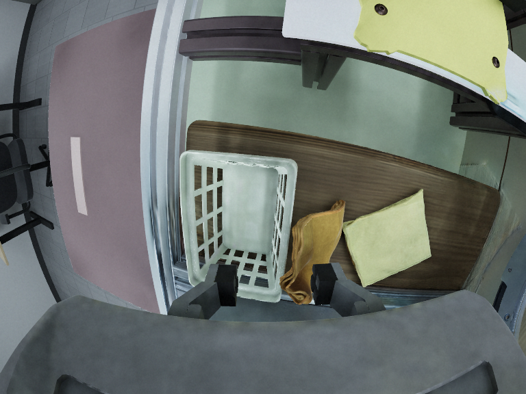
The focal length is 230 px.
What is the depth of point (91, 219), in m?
0.500
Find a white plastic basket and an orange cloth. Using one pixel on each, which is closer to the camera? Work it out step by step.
White plastic basket: at (247, 234), depth ≈ 27.0 cm
Orange cloth: at (324, 232), depth ≈ 20.2 cm
Depths: 20.2 < 27.0
Closer to the camera: orange cloth
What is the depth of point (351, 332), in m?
0.063
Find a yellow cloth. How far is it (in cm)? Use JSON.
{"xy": [407, 241], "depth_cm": 23.3}
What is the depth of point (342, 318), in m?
0.071
